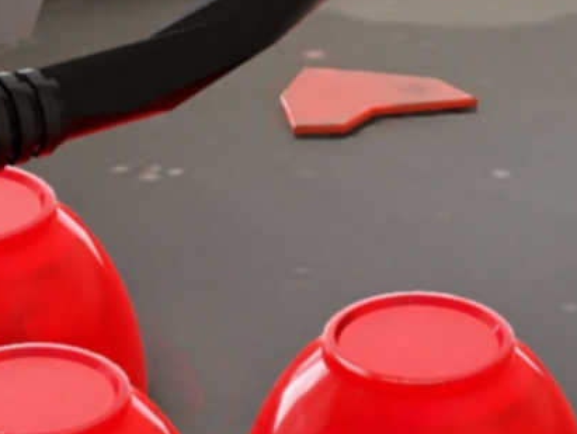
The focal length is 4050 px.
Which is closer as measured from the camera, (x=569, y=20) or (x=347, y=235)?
(x=347, y=235)

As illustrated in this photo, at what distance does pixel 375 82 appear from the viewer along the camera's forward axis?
0.56 meters

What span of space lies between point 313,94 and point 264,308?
0.06 m

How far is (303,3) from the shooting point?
1.079 feet

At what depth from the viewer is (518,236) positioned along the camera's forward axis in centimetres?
51.9

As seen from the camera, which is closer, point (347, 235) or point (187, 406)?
point (187, 406)

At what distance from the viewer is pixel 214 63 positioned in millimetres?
323

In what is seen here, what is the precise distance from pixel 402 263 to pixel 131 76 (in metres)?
0.20

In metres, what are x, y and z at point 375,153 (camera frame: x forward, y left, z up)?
(0.540, -0.012, 0.008)

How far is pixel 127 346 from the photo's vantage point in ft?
1.55

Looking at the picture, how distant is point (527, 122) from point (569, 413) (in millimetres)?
108

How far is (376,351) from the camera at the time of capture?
44.1cm

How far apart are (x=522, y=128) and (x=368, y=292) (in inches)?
2.02

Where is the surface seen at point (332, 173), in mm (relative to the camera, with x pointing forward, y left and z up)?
(535, -6, 6)

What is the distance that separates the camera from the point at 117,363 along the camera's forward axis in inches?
18.53

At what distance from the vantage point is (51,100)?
0.32 metres
